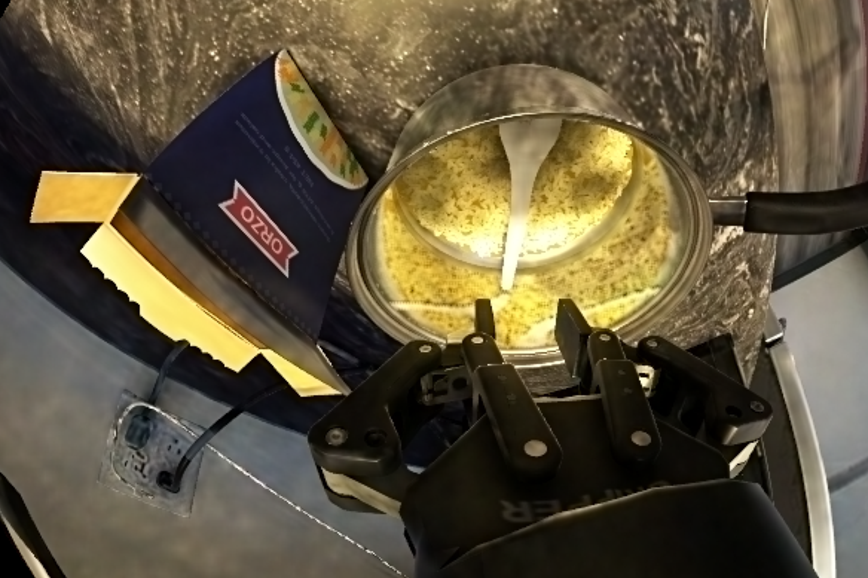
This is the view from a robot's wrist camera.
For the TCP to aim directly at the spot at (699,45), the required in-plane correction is 4.3 inches right and 6.1 inches up.
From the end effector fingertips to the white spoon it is 3.8 inches.
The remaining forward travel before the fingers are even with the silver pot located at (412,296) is 1.8 inches.
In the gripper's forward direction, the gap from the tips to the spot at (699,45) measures 1.2 inches.
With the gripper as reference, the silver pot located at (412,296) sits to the left.
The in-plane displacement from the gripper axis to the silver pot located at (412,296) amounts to 2.4 inches left and 0.4 inches down.
